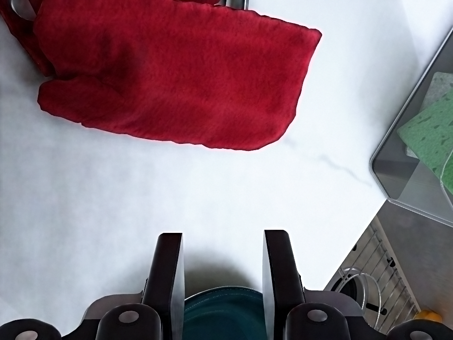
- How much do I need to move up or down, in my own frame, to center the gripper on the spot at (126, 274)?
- down 0.063 m
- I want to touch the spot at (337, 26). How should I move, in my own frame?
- right 0.076 m; up 0.052 m; forward 0.220 m
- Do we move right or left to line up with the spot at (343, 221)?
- right
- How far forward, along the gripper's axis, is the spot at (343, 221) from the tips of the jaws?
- about 0.199 m
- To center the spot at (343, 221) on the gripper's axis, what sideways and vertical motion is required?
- right 0.086 m; down 0.083 m
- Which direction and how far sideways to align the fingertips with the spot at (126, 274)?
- left 0.051 m
